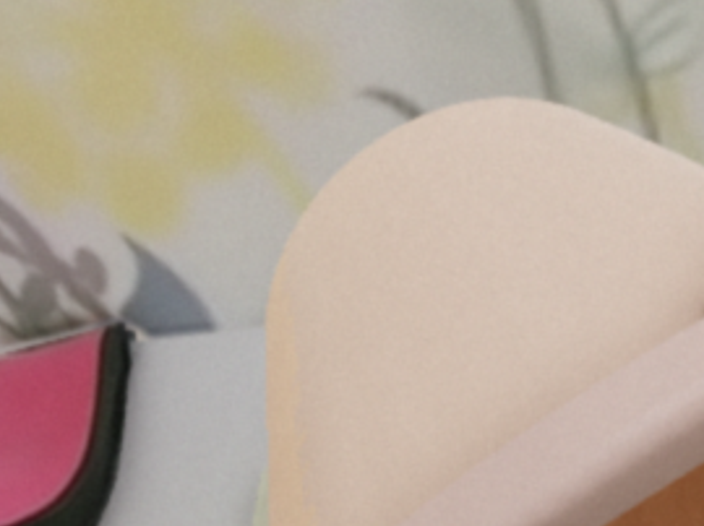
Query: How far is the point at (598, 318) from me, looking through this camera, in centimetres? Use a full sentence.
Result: The z-distance from the camera to the point at (598, 318) is 10.0 cm.
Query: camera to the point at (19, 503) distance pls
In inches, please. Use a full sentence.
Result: Seen from the camera, the point at (19, 503) lies at a depth of 11.4 in.
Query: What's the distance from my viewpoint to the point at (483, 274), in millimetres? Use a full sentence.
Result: Relative to the camera, the point at (483, 274) sits at a depth of 123 mm.
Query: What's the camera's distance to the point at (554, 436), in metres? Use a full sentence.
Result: The camera is separated from the point at (554, 436) by 0.072 m.
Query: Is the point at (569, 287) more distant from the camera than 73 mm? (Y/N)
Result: Y
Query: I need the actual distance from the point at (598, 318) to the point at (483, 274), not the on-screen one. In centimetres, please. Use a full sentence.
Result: distance from the point at (598, 318) to the point at (483, 274) is roughly 2.7 cm
